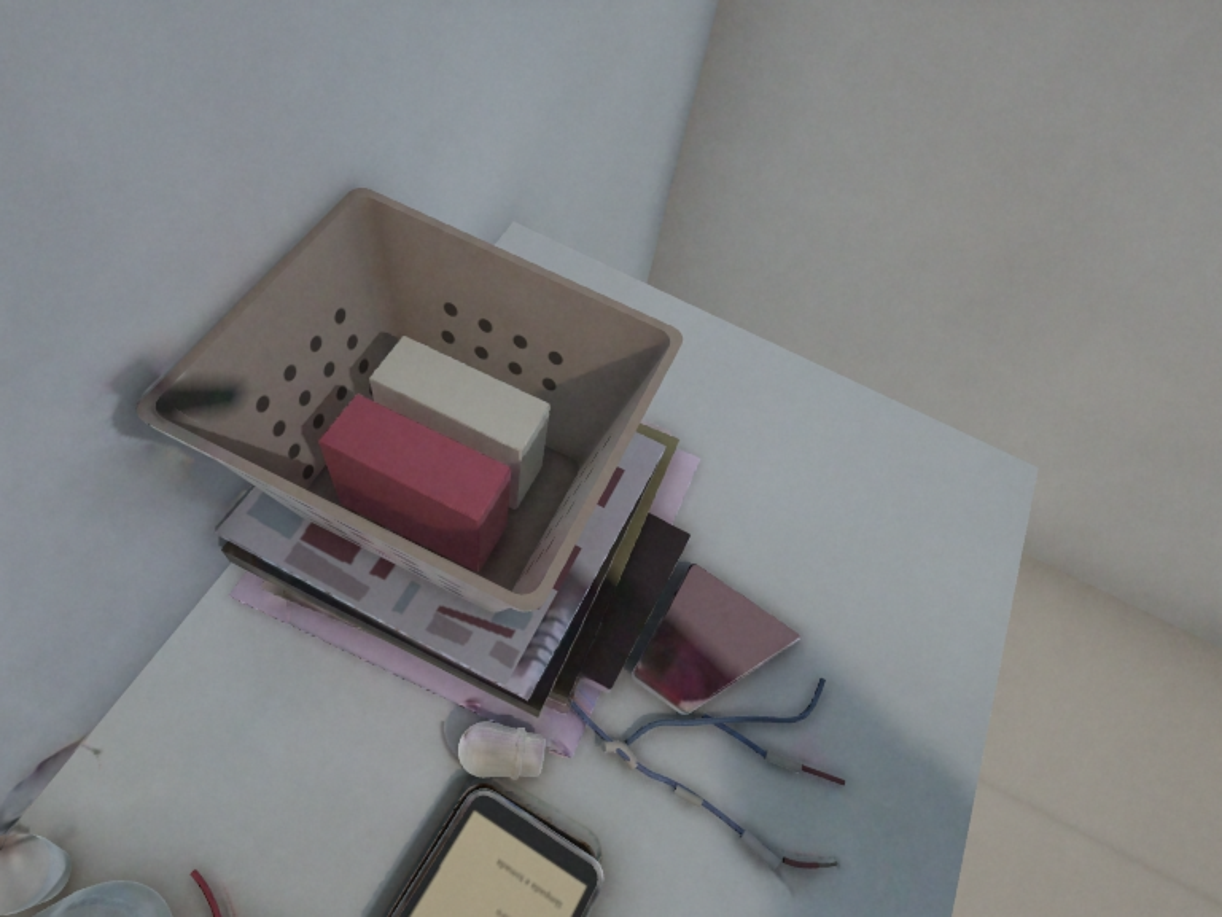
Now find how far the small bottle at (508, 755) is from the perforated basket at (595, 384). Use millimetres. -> Approximately 205 millimeters.
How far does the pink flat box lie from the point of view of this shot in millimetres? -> Approximately 472 millimeters.
